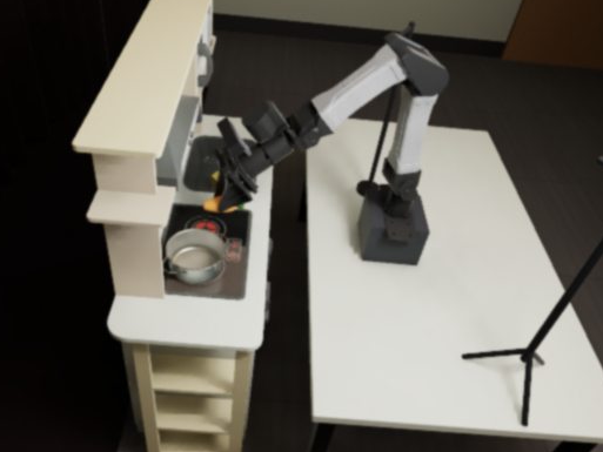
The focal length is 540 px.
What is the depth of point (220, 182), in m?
1.157
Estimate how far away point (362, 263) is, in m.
1.353
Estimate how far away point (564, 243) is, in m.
2.151
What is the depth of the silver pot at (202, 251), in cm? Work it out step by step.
Real size ≈ 11.9 cm
Edges: (165, 248), (221, 262)
Size in pixels = √((221 − 165)² + (262 − 248)²) = 58 px
Depth = focal length × real size / size in pixels = 540 × 11.9 / 58 = 110.8 cm
